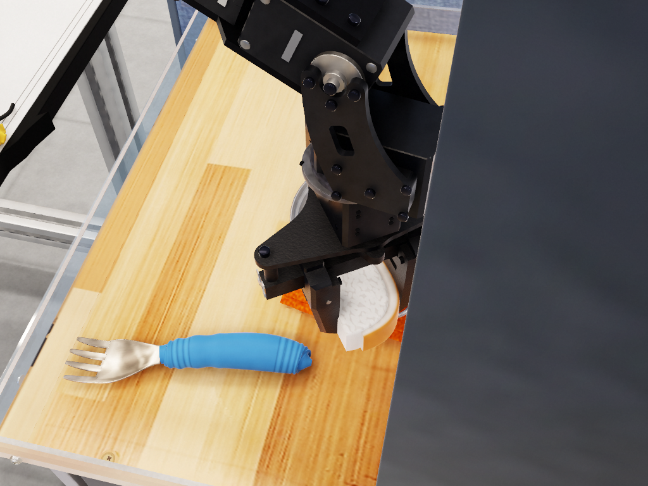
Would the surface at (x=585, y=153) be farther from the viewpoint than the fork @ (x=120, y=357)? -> no
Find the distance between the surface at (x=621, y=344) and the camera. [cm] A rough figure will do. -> 19
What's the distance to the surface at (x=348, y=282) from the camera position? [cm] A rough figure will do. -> 37
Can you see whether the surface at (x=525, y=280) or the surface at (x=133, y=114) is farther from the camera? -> surface at (x=133, y=114)
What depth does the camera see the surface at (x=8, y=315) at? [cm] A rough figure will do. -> 109
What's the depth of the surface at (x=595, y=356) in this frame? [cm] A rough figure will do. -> 20
